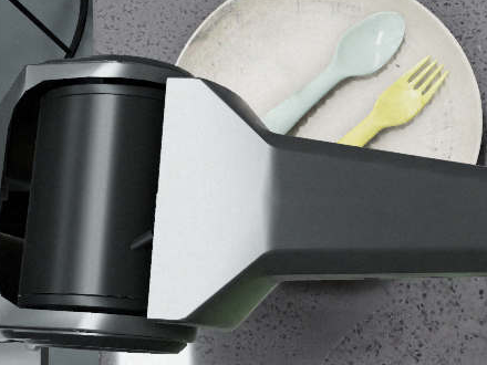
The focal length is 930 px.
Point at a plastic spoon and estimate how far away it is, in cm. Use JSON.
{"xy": [384, 39], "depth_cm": 60.2}
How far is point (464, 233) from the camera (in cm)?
29.4
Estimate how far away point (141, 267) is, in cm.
29.6
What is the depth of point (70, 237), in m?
0.297
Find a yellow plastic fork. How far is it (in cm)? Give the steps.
Position in the image: (389, 103)
Endpoints: (380, 94), (408, 121)
Size in pixels = √((408 − 380)² + (121 − 94)²) = 39 px
Physical size ≈ 2.5 cm
Depth = focal length × physical size ÷ size in pixels = 930 × 2.5 ÷ 39 = 59.6 cm
